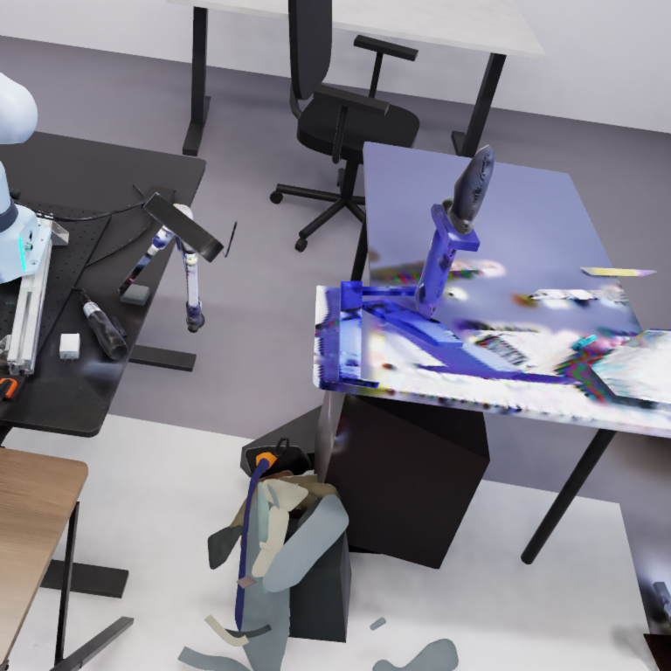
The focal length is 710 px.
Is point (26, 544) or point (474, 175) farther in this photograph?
point (474, 175)

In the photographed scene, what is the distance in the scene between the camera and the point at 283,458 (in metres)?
1.967

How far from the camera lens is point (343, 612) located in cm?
173.4

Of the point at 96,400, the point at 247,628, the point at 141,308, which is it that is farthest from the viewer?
the point at 247,628

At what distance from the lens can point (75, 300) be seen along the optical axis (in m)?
1.484

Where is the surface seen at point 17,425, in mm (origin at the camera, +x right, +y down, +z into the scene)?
(-553, 157, 1240)

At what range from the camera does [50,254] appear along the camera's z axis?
5.062ft

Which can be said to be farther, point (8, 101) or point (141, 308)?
point (141, 308)

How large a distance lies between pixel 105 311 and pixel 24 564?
21.90 inches

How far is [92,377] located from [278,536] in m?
0.529

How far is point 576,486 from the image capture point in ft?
5.835

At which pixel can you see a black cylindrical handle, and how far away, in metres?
(93, 311), 1.419 metres

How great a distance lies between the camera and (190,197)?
1.837 meters

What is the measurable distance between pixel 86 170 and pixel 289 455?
93.0 cm

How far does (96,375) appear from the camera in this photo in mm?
1340

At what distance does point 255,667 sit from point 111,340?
34.13 inches

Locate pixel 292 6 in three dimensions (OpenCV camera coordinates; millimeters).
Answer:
(-147, -1116, 2423)

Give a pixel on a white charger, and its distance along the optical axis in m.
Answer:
(70,351), 1.346 m

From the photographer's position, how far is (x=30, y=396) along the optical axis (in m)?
1.279
